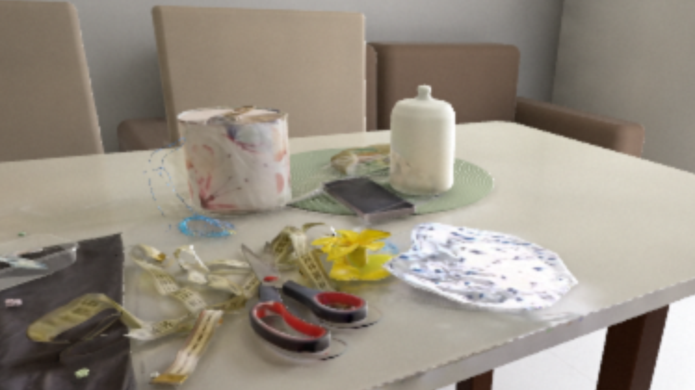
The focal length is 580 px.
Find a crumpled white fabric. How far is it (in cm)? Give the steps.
Location: (448, 257)
Edge pixels: (398, 254), (574, 284)
Size in the image = √((574 - 398)² + (284 - 254)²) = 179 px
True size ≈ 18.0 cm
Distance from the camera = focal length × true size / size in the image = 580 × 18.0 / 179 = 58.3 cm
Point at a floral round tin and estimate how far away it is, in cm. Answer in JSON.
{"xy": [218, 156], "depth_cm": 69.4}
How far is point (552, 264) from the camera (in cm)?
60.9
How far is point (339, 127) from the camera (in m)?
1.463
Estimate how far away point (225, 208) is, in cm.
72.1
